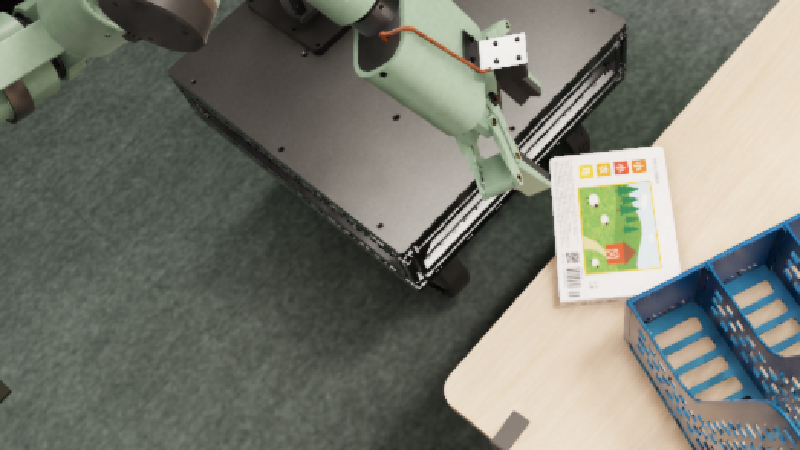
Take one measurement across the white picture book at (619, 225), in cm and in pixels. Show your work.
True size: about 12.3 cm
Edges: (555, 232), (672, 221)
Size in the image = sqrt((672 - 555)^2 + (232 - 221)^2) = 118 px
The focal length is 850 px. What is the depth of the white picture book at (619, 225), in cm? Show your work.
Distance = focal length * true size / size in the image = 850 * 12.3 / 118 = 88.6 cm
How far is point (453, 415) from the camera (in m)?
1.54
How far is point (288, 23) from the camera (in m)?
1.45
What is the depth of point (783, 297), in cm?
85.7
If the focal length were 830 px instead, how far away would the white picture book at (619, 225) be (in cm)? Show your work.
Distance = focal length * true size / size in the image = 830 * 12.3 / 118 = 86.5 cm
